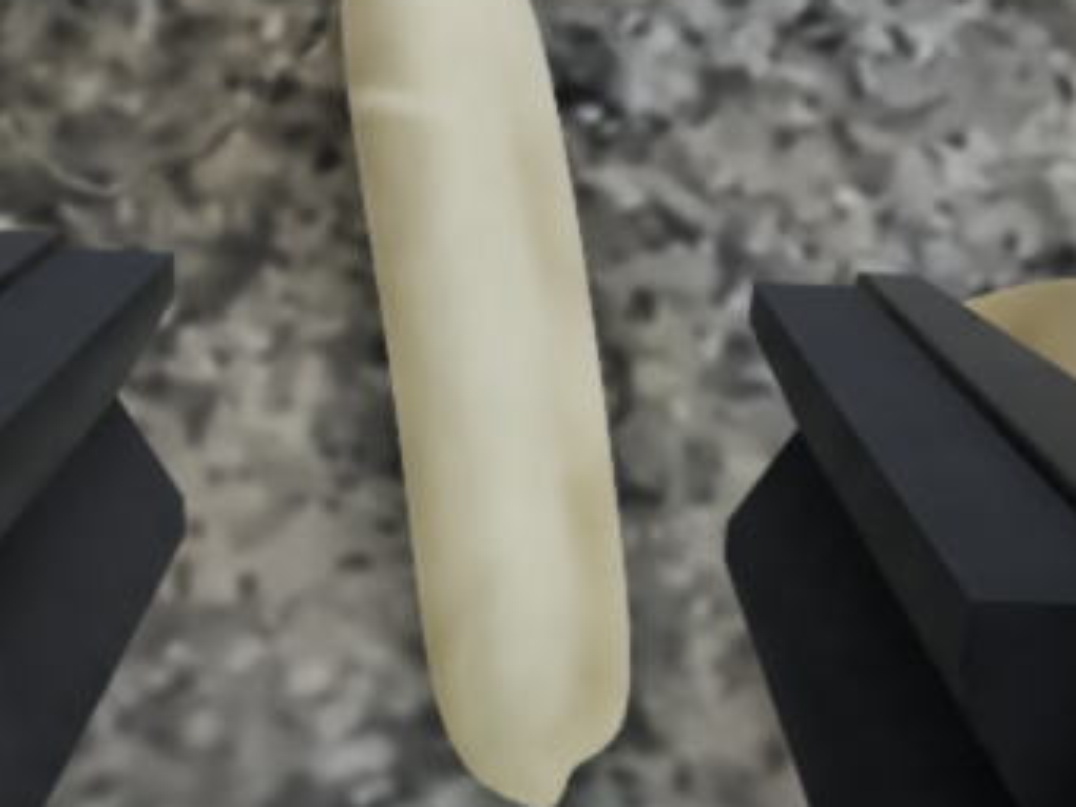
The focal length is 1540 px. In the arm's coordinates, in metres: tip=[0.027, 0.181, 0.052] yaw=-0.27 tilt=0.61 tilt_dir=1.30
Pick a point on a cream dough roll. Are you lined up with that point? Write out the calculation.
Cream dough roll: at (533, 457)
Where the gripper would land, going straight down: (465, 589)
Gap right in the image ~ 0.008 m
Gap up in the image ~ 0.016 m
Image right, in the arm's axes = (cos(yaw), sin(yaw)) = (cos(-0.27), sin(-0.27)) = (0.964, -0.267)
Image up, in the arm's axes = (-sin(yaw), cos(yaw)) = (0.267, 0.964)
Move = gap right * image right + gap up * image up = 0.008 * (0.964, -0.267) + 0.016 * (0.267, 0.964) = (0.012, 0.013) m
Target = tip + move = (0.027, 0.181) + (0.012, 0.013) = (0.039, 0.194) m
Distance to move = sqrt(0.012**2 + 0.013**2) = 0.018 m
Lined up (within 0.02 m)? 0.018 < 0.02, so yes
